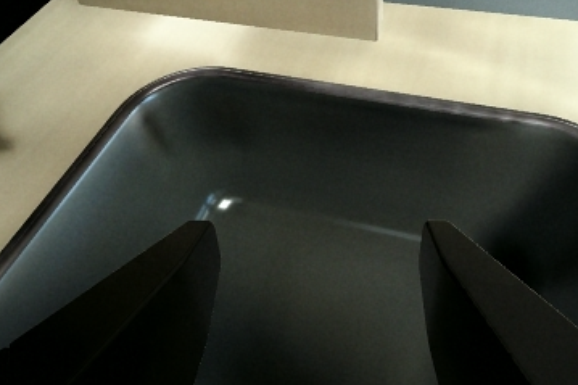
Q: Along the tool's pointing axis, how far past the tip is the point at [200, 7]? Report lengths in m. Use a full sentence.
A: Projected onto the approach axis, the distance from the fingertips to the point at [200, 7] comes to 0.180 metres.
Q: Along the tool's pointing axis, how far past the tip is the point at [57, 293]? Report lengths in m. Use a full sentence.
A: Projected onto the approach axis, the distance from the fingertips to the point at [57, 293] comes to 0.056 metres.
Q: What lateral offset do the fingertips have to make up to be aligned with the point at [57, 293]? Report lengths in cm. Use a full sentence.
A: The lateral shift required before the jaws line up with the point at [57, 293] is 10.5 centimetres to the left.
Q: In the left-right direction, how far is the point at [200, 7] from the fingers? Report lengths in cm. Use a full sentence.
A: The left-right offset of the point at [200, 7] with respect to the end effector is 6.8 centimetres to the left.
